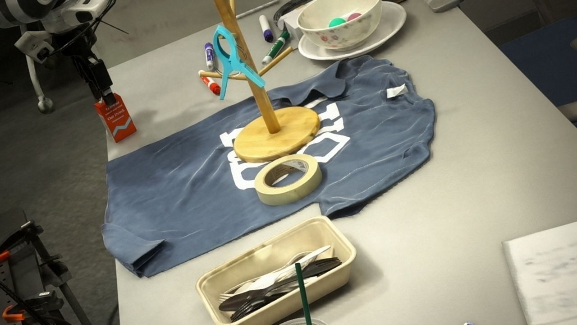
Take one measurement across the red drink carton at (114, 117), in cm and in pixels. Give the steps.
True size ≈ 5.7 cm
Edges: (103, 123), (127, 111)
Size in pixels = √((127 − 103)² + (123 − 111)²) = 27 px
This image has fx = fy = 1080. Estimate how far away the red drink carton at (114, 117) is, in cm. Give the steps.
Depth = focal length × true size / size in pixels = 1080 × 5.7 / 27 = 228.0 cm
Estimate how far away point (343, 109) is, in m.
1.950
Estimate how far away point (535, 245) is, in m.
1.441
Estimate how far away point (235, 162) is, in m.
1.927
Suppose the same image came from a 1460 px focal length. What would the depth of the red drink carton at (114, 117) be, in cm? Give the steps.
Depth = focal length × true size / size in pixels = 1460 × 5.7 / 27 = 308.2 cm
